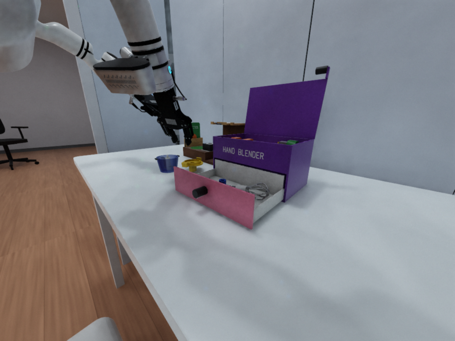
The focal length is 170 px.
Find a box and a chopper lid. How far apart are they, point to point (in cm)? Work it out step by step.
Box: pixel (273, 116), depth ≈ 47.8 cm
Chopper lid: pixel (185, 164), depth ≈ 49.9 cm
Difference in the image plane ≈ 29.4 cm
Depth difference = 49.9 - 47.8 = 2.1 cm
Total distance = sqrt(difference in the image plane^2 + depth difference^2) = sqrt(29.4^2 + 2.1^2) = 29.5 cm
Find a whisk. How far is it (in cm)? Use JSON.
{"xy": [246, 188], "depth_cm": 36.0}
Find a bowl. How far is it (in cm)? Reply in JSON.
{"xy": [169, 166], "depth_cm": 51.5}
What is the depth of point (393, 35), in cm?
42.0
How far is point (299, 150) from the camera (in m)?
0.349
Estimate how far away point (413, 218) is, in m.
0.300
